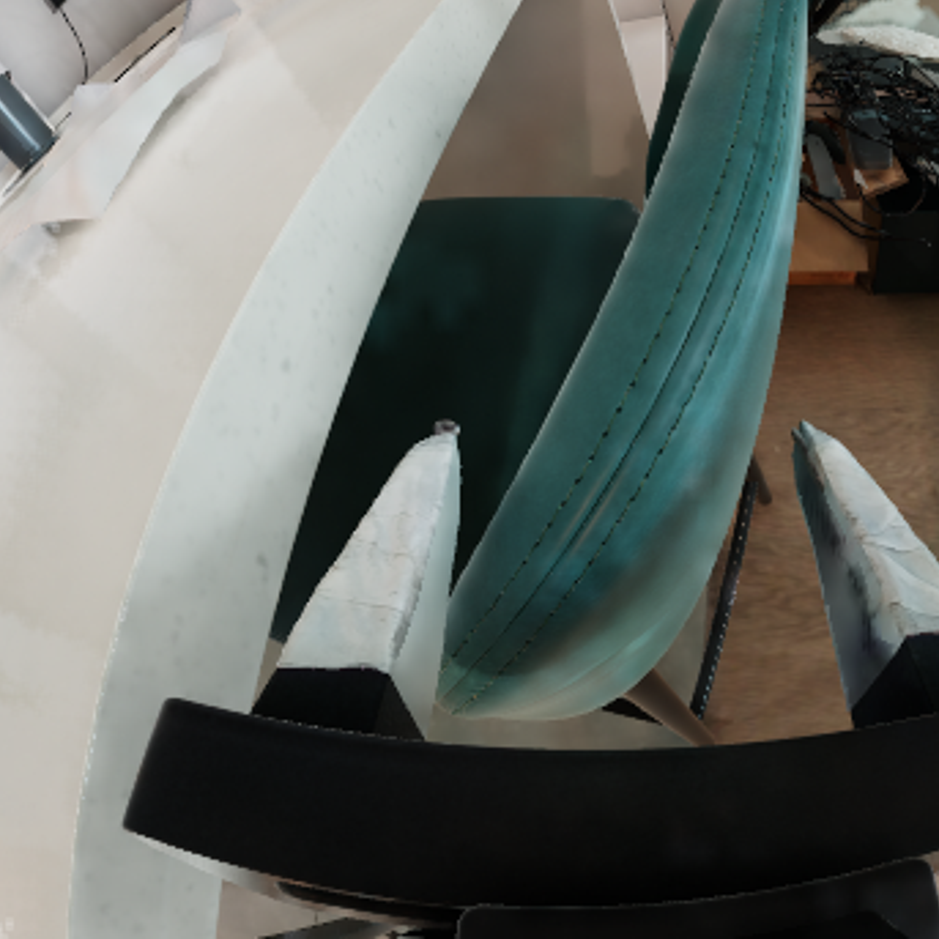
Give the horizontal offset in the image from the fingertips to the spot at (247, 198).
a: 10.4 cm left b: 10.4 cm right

a: 10.4 cm left

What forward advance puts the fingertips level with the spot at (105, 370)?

1.5 cm

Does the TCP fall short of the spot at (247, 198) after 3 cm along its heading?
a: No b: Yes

b: Yes

